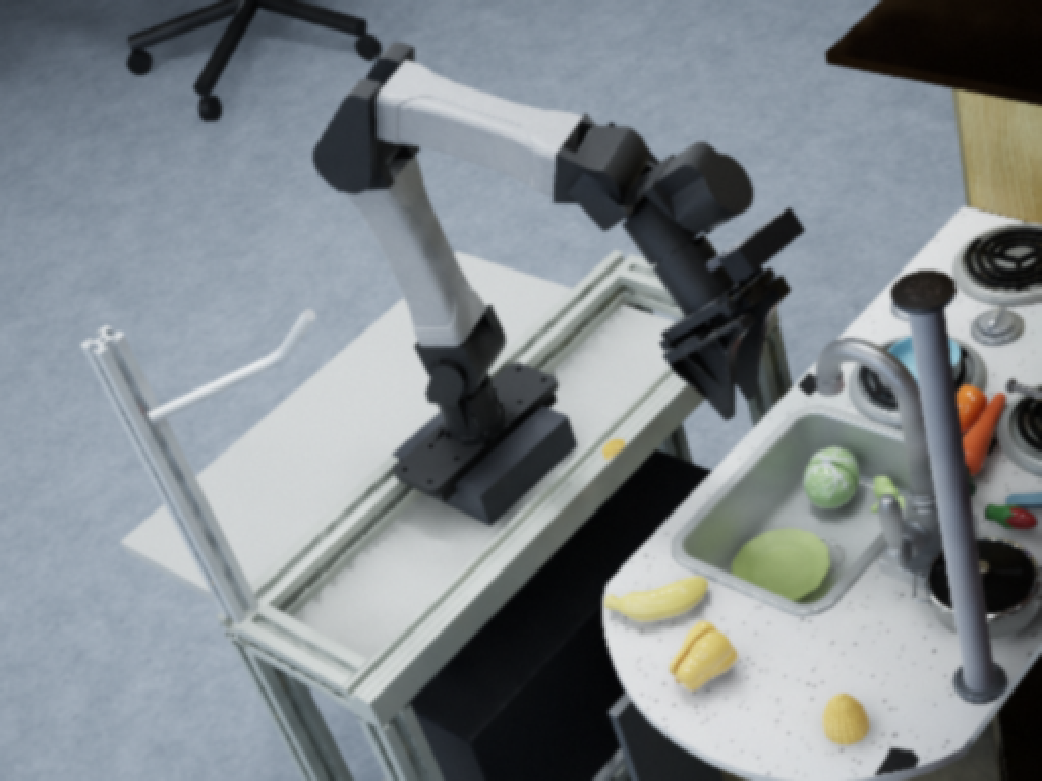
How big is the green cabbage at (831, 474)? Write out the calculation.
True size ~ 6.2 cm
Edge pixels: (831, 447), (831, 507)
Size in pixels = 507 - 447 = 60 px
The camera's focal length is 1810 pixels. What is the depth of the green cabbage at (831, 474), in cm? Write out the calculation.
Distance = focal length * true size / size in pixels = 1810 * 6.2 / 60 = 187.0 cm
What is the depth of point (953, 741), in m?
1.504
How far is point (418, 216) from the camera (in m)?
1.752
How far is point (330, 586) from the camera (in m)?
1.900
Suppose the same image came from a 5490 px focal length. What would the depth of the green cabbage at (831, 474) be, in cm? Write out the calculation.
Distance = focal length * true size / size in pixels = 5490 * 6.2 / 60 = 567.3 cm
